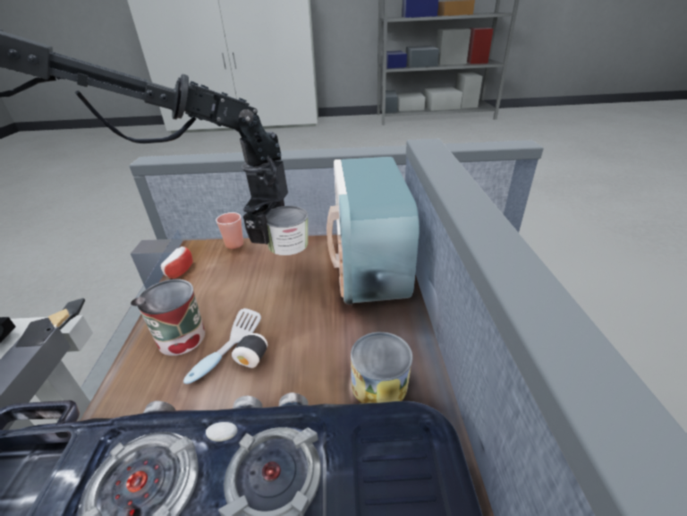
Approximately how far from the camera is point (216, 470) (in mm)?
303

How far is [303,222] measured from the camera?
532mm

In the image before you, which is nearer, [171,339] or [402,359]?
[402,359]

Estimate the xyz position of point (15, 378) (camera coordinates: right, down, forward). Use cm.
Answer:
(-39.0, 14.3, 44.0)

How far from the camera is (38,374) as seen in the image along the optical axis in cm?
47.2

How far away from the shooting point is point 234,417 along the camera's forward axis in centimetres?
33.7

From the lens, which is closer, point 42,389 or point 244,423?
point 244,423

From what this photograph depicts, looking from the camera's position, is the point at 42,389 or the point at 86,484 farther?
the point at 42,389

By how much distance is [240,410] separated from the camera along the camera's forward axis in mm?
344

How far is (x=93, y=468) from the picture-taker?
1.008 ft

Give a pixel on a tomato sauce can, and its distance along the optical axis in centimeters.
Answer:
(178, 305), 42.7 centimeters

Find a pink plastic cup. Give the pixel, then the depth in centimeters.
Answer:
(230,237), 64.4 centimeters

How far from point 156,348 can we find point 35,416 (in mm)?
135

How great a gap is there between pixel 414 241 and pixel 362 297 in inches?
4.14

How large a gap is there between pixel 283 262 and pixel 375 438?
363mm

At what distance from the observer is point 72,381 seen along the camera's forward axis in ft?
2.192

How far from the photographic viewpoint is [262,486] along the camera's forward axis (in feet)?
0.939

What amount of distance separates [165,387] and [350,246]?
0.878ft

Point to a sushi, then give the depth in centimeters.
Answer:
[254,345], 42.8 centimeters

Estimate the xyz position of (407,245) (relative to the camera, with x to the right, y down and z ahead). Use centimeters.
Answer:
(7.8, -1.5, 45.2)
